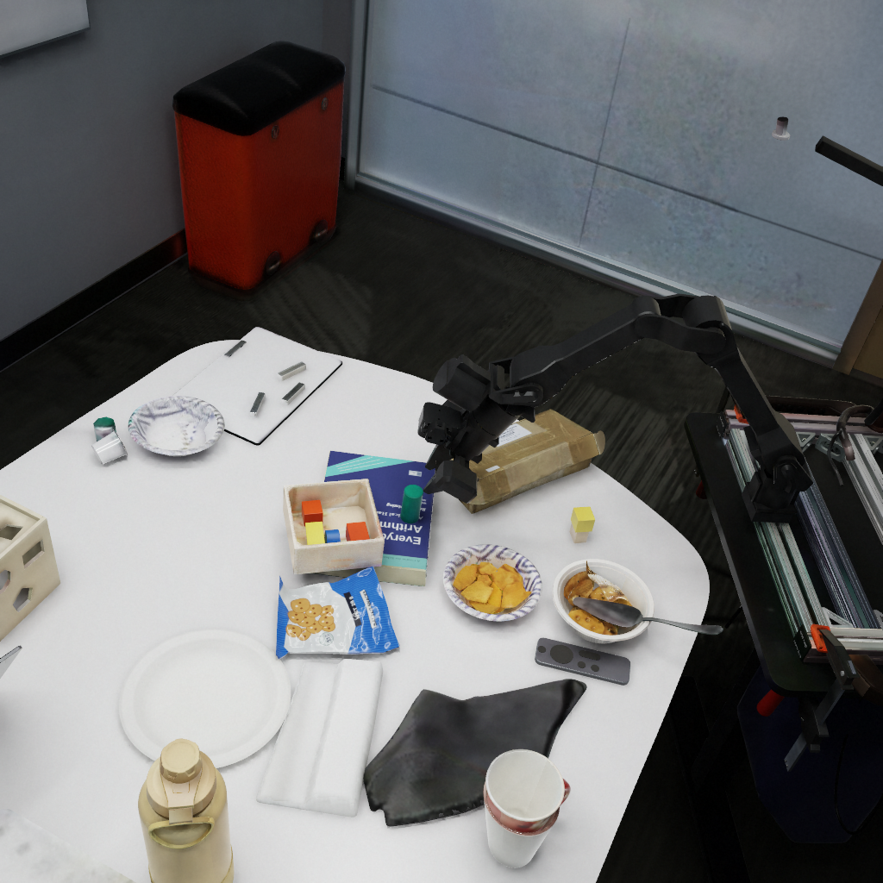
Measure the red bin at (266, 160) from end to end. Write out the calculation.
Real size: about 82.5 cm
Opposite edges: (247, 300), (260, 49)
Size in pixels = sqrt((260 - 247)^2 + (300 - 49)^2) = 251 px
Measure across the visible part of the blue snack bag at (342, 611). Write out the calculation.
Real size: about 16.0 cm
Opposite edges: (277, 615), (387, 609)
Size in pixels = sqrt((387 - 277)^2 + (615 - 609)^2) = 110 px
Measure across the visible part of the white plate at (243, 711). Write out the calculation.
Real size: about 22.5 cm
Opposite edges: (122, 686), (288, 707)
Size in pixels = sqrt((288 - 122)^2 + (707 - 686)^2) = 167 px
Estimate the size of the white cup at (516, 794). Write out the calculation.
Real size: about 9.3 cm
Opposite edges: (497, 819), (547, 758)
Size in pixels = sqrt((547 - 497)^2 + (819 - 758)^2) = 79 px
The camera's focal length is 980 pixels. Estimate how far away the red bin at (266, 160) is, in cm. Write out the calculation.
Depth = focal length * real size / size in pixels = 980 * 82.5 / 251 = 322.1 cm
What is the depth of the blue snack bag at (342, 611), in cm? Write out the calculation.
Depth = focal length * real size / size in pixels = 980 * 16.0 / 110 = 142.5 cm
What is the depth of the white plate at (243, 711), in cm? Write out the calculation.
Depth = focal length * real size / size in pixels = 980 * 22.5 / 167 = 132.0 cm
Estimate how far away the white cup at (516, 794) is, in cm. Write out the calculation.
Depth = focal length * real size / size in pixels = 980 * 9.3 / 79 = 115.4 cm
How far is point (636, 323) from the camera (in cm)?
129.7
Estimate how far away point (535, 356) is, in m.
1.38
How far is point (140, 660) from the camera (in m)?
1.36
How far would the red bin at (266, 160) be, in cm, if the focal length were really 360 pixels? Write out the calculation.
Depth = focal length * real size / size in pixels = 360 * 82.5 / 251 = 118.3 cm
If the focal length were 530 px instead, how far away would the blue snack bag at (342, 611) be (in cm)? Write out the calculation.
Depth = focal length * real size / size in pixels = 530 * 16.0 / 110 = 77.1 cm
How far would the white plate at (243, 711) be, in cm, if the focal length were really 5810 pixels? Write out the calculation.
Depth = focal length * real size / size in pixels = 5810 * 22.5 / 167 = 782.8 cm
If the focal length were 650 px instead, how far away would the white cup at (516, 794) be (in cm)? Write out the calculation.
Depth = focal length * real size / size in pixels = 650 * 9.3 / 79 = 76.5 cm
